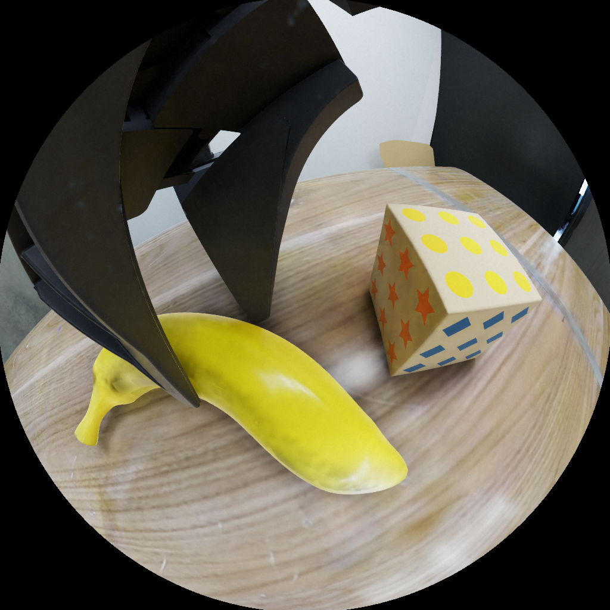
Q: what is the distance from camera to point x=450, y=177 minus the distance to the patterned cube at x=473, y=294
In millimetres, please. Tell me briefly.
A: Roughly 201 mm farther from the camera.
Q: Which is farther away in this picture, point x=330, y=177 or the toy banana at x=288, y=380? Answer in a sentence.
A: Point x=330, y=177 is further away.
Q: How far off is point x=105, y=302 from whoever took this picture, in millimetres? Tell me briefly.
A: Around 24 mm.
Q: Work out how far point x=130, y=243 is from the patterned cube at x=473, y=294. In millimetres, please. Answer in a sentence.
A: I'd say 82 mm.
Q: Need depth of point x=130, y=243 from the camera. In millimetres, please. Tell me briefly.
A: Approximately 26 mm.
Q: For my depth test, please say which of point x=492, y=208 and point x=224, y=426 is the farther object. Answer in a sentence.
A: Point x=492, y=208 is the more distant one.
